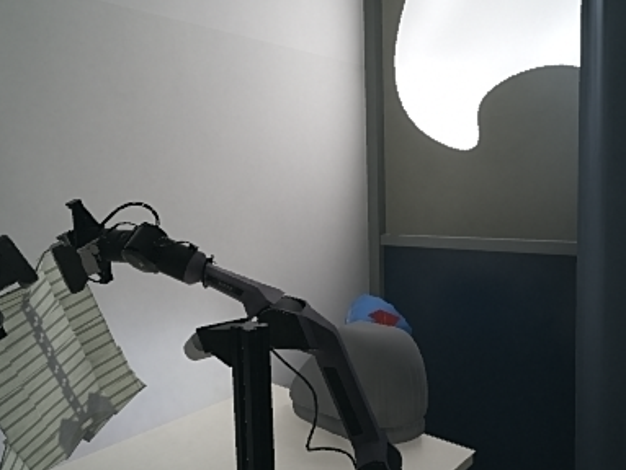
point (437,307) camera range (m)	2.0
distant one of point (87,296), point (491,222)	point (491,222)
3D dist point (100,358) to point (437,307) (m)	1.3
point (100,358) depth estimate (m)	1.1
